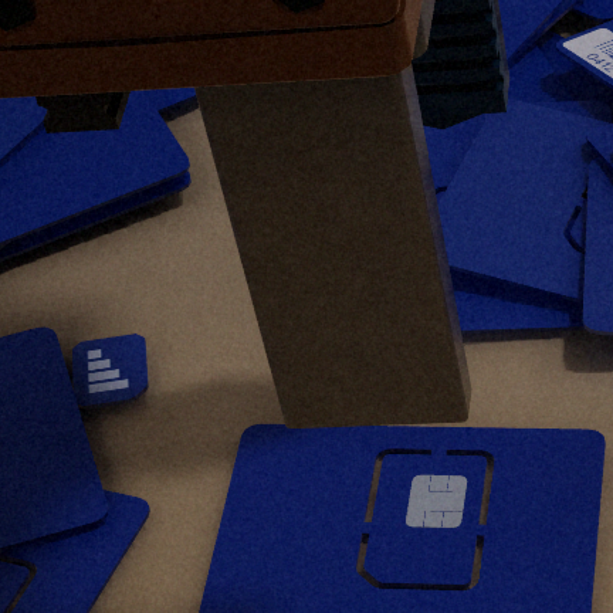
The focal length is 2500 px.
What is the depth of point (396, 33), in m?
0.22
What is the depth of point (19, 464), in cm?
37.6
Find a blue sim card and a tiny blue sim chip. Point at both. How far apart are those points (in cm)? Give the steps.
Blue sim card: pixel (40, 497), depth ~ 37.1 cm
Tiny blue sim chip: pixel (108, 371), depth ~ 39.3 cm
Gap in the image plane ~ 1.9 cm
Depth gap = 39.3 - 37.1 = 2.2 cm
Distance = sqrt(gap in the image plane**2 + depth gap**2) = sqrt(1.9**2 + 2.2**2) = 2.9 cm
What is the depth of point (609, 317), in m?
0.39
